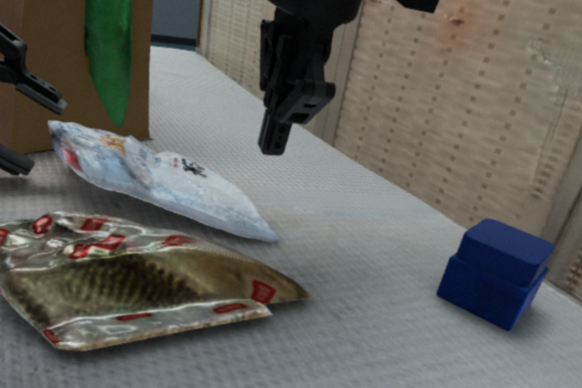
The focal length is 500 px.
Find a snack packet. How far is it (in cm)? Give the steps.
Position in the image: (128, 175)
Edge pixels: (50, 138), (257, 212)
Size in pixels = sqrt((257 - 50)^2 + (212 - 138)^2) = 220 px
Real size ≈ 19.1 cm
Distance = focal length * real size / size in pixels = 500 * 19.1 / 220 = 43.4 cm
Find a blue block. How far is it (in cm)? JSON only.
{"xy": [509, 273], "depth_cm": 37.2}
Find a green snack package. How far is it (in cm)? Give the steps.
Position in the image: (109, 14)
Edge pixels: (84, 29), (132, 29)
Size in pixels = 132 - 84 = 48 px
Real size ≈ 5.0 cm
Distance = focal length * real size / size in pixels = 500 * 5.0 / 48 = 52.1 cm
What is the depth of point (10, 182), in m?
0.459
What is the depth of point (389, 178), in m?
0.840
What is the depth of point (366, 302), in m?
0.388
